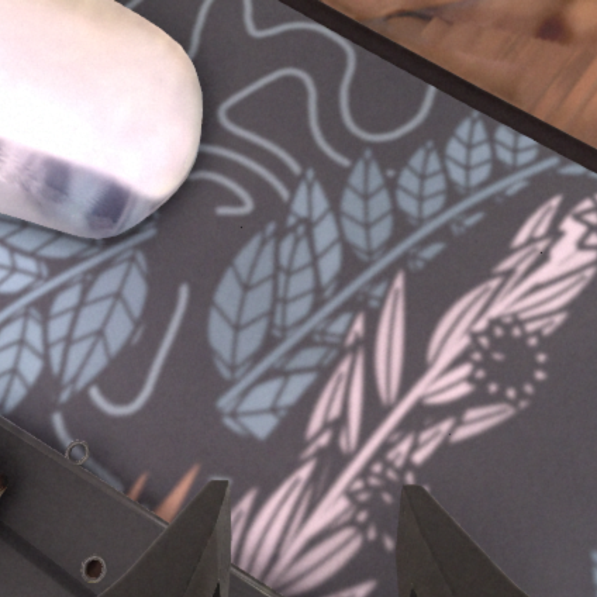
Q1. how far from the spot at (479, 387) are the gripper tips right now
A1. 0.074 metres.

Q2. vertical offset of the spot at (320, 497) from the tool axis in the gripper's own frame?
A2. Down 0.035 metres.

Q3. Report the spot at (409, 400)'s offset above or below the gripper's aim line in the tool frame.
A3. Down 0.019 metres.

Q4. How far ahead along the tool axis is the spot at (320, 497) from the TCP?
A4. 0.044 metres.

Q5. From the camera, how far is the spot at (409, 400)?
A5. 0.178 metres.

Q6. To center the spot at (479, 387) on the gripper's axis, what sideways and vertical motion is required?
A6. Right 0.039 metres, down 0.017 metres.

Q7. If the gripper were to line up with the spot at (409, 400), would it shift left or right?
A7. Right.

